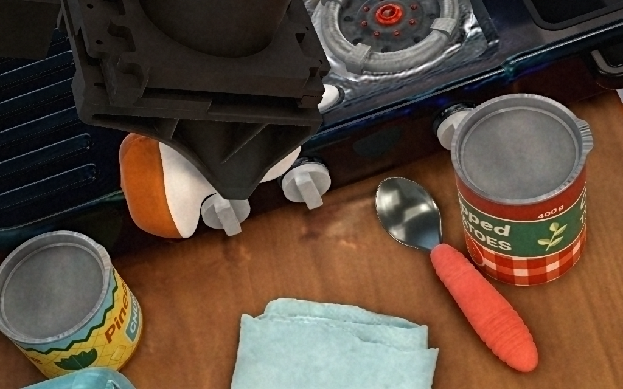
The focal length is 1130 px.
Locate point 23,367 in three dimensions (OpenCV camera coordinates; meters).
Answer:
(-0.162, 0.097, 0.634)

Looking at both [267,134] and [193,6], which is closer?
[193,6]

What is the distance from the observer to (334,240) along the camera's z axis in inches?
25.16

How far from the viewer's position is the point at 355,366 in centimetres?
58.1

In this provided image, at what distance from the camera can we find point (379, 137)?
0.62 meters

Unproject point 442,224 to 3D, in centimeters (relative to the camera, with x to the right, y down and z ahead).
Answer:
(7.2, 1.7, 62.4)

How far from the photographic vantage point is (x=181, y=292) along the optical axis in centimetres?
64.1

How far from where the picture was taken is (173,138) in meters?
0.46

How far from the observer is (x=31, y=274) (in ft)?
1.98

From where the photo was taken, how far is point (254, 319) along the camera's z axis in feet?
2.00

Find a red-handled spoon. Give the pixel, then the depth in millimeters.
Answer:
(420, 214), 633 millimeters

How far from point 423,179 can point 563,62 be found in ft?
0.34

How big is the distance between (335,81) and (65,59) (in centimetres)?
17.1

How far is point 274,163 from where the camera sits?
0.50m

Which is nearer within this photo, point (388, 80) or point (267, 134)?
point (267, 134)

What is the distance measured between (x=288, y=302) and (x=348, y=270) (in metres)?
0.04

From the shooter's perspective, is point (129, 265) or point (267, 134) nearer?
point (267, 134)

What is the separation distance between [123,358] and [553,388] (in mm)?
230
